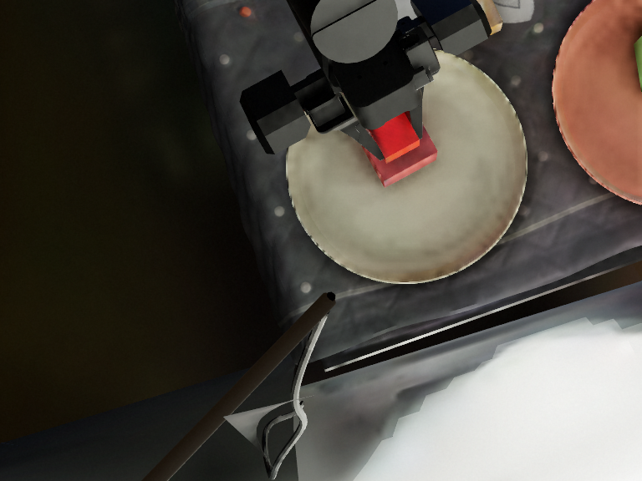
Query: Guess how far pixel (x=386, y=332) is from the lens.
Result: 1074 mm
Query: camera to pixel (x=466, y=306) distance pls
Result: 1058 mm
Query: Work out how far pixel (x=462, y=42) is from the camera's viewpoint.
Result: 920 mm
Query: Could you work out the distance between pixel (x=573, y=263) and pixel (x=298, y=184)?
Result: 236 mm
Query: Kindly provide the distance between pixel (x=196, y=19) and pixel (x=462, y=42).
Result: 280 mm
